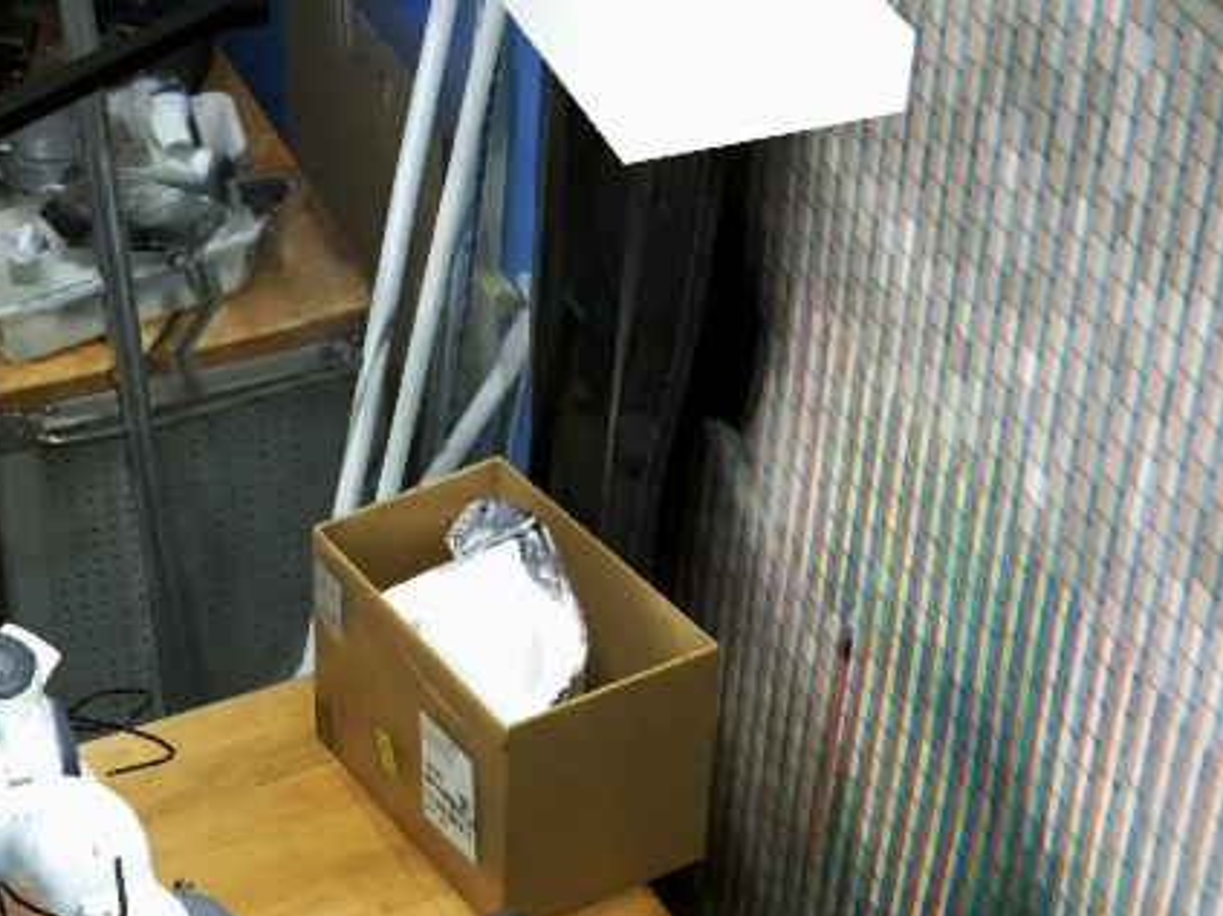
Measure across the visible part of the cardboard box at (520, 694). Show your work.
Physical span: about 53.6 cm
Edges: (355, 511), (678, 869)
Span in the image = sqrt((678 - 355)^2 + (869 - 511)^2) = 482 px
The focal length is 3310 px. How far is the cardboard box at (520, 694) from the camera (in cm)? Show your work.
Depth = focal length * physical span / span in the image = 3310 * 53.6 / 482 = 368.1 cm
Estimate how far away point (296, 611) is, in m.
4.641
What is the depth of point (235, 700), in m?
3.879
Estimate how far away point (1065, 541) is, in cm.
314.8
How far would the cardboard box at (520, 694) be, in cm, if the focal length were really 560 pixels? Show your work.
Depth = focal length * physical span / span in the image = 560 * 53.6 / 482 = 62.3 cm
